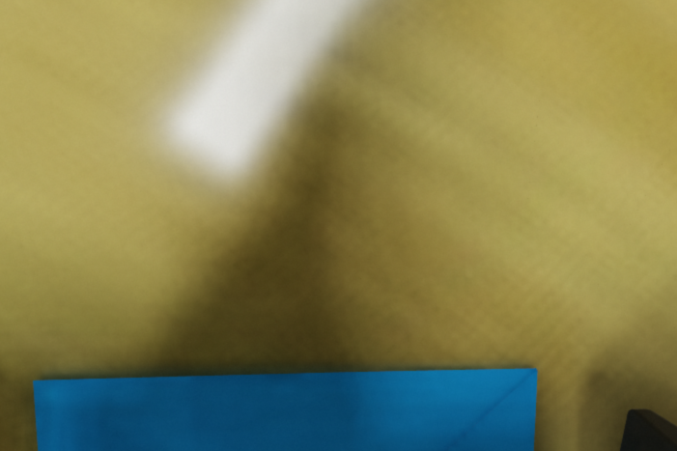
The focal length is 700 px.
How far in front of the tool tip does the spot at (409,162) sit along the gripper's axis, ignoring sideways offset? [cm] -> 2.2
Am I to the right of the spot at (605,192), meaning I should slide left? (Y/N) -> N
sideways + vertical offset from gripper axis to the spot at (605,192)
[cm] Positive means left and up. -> (-5.0, 3.1)
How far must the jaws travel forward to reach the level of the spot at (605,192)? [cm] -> 2.1
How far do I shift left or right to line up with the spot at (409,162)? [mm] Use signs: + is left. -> -18
